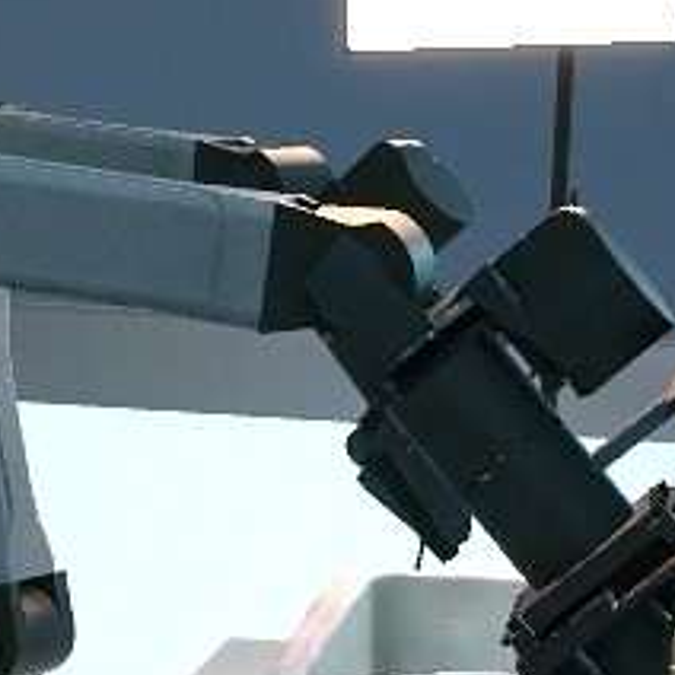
Q1. Tell me the distance between the camera and pixel column 415, row 249. Give it in cm.
A1. Roughly 125cm from the viewpoint.

Q2. Tell me the distance between the camera and pixel column 361, row 609. Give it in cm.
A2. Roughly 194cm from the viewpoint.

Q3. Tell me the distance between the camera and pixel column 128, row 230. Give it in cm.
A3. Roughly 126cm from the viewpoint.

Q4. Tell me the distance between the camera and pixel column 491, row 450. Give it in cm.
A4. Roughly 124cm from the viewpoint.

Q5. Tell me the distance between the camera and pixel column 603, row 313. Give it in cm.
A5. Roughly 123cm from the viewpoint.

